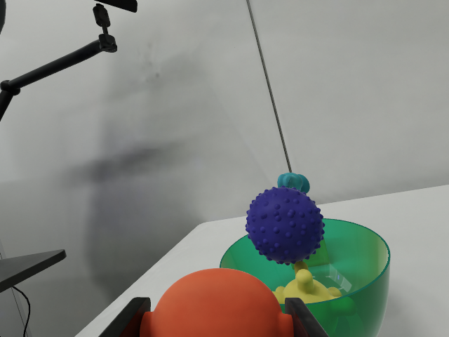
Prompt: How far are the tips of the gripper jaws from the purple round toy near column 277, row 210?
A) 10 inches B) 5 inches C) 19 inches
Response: B

